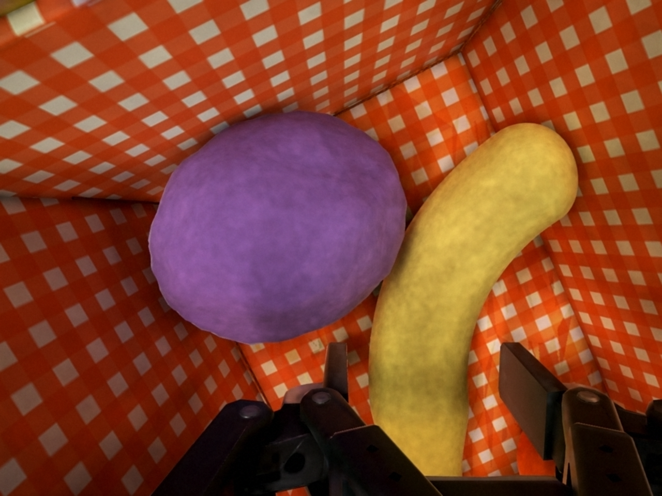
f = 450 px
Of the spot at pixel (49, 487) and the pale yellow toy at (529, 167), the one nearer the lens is the spot at pixel (49, 487).
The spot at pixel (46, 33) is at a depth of 7cm.
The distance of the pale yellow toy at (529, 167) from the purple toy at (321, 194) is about 6cm.
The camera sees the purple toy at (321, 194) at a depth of 11cm.
